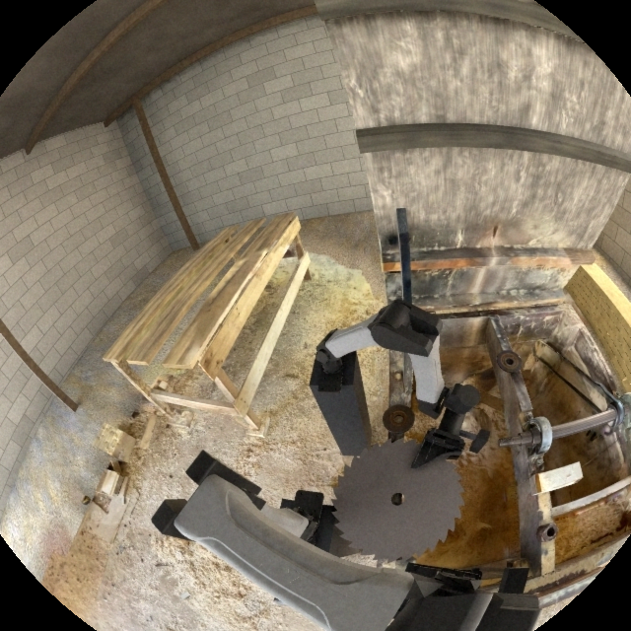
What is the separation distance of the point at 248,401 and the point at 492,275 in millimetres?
1242

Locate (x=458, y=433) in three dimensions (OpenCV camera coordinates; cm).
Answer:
(34.2, 28.1, 52.4)

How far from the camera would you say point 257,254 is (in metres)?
1.621

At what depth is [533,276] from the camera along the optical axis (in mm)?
707

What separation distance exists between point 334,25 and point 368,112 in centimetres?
18.3

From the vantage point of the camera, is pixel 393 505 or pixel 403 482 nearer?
pixel 393 505

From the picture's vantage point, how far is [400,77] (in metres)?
0.305

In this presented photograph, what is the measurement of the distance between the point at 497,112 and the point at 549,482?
78.8cm

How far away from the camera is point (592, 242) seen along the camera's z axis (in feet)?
1.611

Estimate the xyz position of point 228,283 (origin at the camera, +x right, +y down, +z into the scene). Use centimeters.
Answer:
(-48.5, -17.8, 141.1)

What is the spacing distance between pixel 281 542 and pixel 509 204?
29.82 inches

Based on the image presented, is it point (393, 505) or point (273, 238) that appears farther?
point (273, 238)

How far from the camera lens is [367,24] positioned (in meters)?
0.225

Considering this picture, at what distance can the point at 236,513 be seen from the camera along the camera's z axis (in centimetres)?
15.6

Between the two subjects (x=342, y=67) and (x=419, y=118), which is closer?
(x=342, y=67)

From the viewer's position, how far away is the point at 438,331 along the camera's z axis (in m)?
0.487

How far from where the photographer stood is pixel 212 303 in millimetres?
1282
